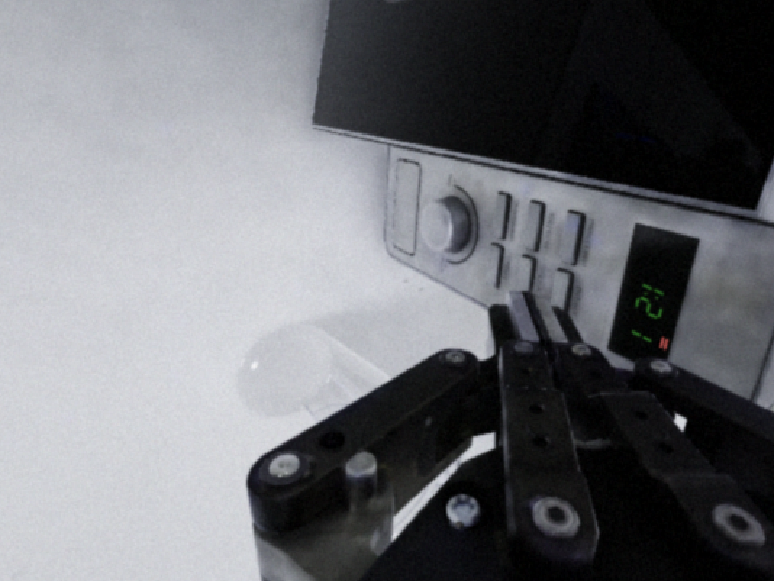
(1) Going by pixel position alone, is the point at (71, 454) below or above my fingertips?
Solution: below
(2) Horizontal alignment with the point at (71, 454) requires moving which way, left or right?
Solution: left
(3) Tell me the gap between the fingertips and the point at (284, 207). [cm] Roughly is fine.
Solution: 19
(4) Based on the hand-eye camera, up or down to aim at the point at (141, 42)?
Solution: up
